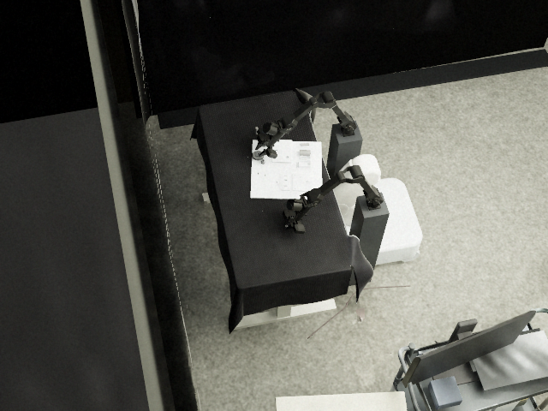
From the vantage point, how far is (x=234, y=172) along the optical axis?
14.545 ft

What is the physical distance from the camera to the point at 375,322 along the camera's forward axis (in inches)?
190.57

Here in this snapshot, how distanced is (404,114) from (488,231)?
1049 mm

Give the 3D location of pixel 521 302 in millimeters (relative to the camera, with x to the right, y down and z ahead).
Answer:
(1498, 587, 4939)

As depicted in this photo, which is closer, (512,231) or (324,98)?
(324,98)

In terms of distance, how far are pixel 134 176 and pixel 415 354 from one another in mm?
2344

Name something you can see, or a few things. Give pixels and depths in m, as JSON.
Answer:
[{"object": "monitor", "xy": [447, 357], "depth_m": 3.557}, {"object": "small grey box", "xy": [442, 399], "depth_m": 3.704}]

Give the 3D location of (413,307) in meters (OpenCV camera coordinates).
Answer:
(0.834, 0.614, 4.899)

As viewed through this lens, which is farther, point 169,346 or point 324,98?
point 169,346

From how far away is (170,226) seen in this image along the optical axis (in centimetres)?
515.6

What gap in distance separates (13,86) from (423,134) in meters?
2.75

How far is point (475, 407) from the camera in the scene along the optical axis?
375.1 cm

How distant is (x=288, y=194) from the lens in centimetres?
435.8

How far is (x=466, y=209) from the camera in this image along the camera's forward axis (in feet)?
17.36

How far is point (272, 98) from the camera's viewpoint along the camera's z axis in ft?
15.50

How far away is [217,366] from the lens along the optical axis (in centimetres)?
466.5

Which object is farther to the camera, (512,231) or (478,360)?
(512,231)

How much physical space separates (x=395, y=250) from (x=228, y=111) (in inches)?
50.70
